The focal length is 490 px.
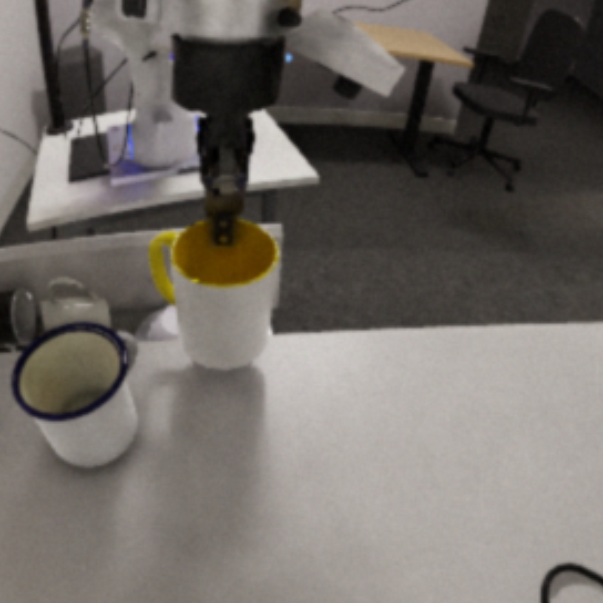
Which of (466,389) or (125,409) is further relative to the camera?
(466,389)

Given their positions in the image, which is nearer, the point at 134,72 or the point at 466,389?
the point at 466,389

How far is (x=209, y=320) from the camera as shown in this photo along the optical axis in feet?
1.166

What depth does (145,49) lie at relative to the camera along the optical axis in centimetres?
80.3

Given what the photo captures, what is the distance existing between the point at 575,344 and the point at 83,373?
0.521 meters

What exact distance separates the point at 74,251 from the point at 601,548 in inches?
29.29

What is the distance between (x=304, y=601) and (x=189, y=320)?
0.224 meters

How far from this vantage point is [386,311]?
71.86 inches

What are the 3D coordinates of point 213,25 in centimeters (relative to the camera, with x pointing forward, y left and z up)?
(24.3, 5.0, 15.7)

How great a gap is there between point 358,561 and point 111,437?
208 millimetres

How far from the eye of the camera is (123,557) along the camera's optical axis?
0.993 ft

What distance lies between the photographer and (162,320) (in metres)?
0.676

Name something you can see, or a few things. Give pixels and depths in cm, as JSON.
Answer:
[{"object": "white mug", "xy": [89, 411], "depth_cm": 29.9}, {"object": "dark mug", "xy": [3, 326], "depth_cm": 62.7}]

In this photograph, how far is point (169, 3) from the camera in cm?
24.4

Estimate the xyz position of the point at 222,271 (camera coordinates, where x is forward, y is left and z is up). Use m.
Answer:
(0.422, 0.069, 0.027)

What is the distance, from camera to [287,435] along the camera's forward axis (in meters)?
0.393

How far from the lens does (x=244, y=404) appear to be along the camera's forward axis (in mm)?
412

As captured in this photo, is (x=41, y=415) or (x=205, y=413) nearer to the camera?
(x=41, y=415)
